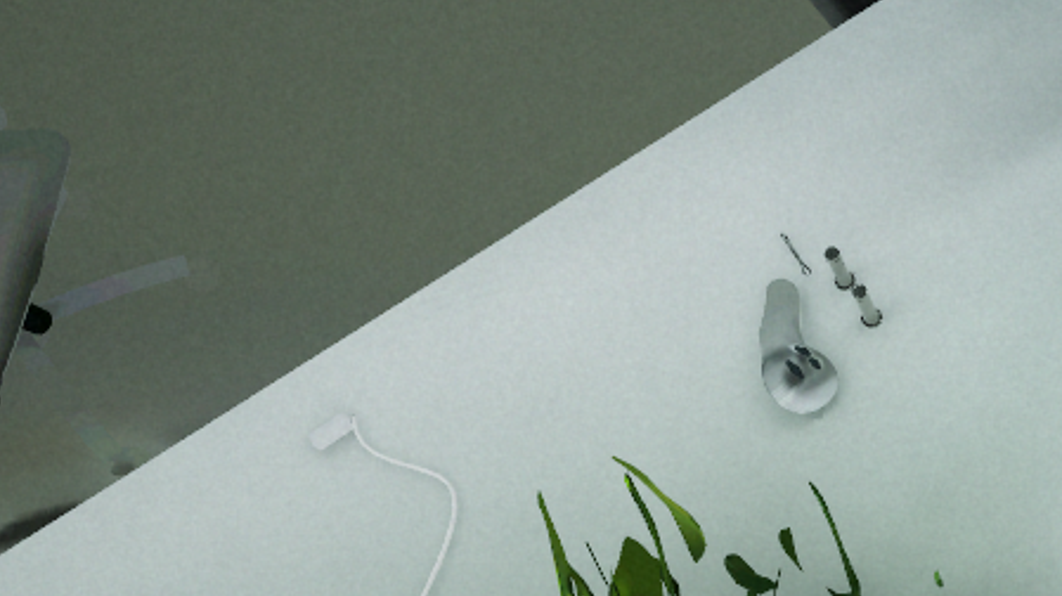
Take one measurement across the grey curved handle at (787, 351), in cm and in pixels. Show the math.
Actual span ≈ 10.5 cm
Endpoints: (766, 305), (815, 410)
Span in the image = √((815 − 766)² + (410 − 305)²) = 116 px
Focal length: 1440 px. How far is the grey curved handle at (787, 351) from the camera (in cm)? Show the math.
Depth = focal length × actual span ÷ span in the image = 1440 × 10.5 ÷ 116 = 130.3 cm
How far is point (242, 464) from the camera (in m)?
1.425
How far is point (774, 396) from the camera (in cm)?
124.5
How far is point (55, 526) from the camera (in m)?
1.457
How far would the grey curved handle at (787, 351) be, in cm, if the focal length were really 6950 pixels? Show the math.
Depth = focal length × actual span ÷ span in the image = 6950 × 10.5 ÷ 116 = 629.1 cm
